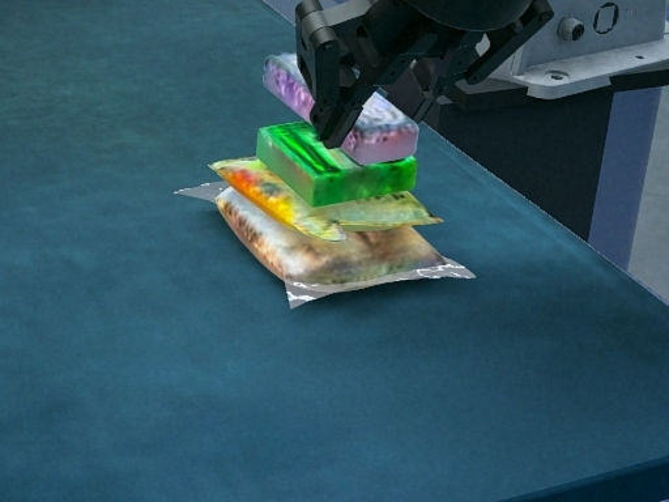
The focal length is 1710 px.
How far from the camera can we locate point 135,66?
44.52 inches

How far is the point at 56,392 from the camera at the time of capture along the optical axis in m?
0.784

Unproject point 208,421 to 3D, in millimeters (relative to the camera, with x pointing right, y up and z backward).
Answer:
(-57, -77, -774)

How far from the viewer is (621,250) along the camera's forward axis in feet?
5.197

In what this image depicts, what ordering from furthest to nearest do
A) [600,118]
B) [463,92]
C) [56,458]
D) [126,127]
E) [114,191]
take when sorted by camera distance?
[600,118]
[463,92]
[126,127]
[114,191]
[56,458]

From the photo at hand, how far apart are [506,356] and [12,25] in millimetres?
495

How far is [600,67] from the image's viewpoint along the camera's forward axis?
1.162 m

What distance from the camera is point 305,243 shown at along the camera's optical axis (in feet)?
2.901

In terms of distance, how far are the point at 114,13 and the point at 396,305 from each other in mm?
427

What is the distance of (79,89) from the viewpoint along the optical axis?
1.089 m

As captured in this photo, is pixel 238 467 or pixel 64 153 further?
pixel 64 153

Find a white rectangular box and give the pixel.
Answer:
(386, 131)

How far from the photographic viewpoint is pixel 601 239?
156.4 cm

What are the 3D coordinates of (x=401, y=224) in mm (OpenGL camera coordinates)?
(35, 14, -883)

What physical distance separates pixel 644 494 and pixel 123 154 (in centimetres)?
38.9

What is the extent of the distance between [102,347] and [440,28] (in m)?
0.221

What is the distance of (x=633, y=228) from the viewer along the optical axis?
1.582 meters

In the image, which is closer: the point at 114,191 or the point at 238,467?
the point at 238,467
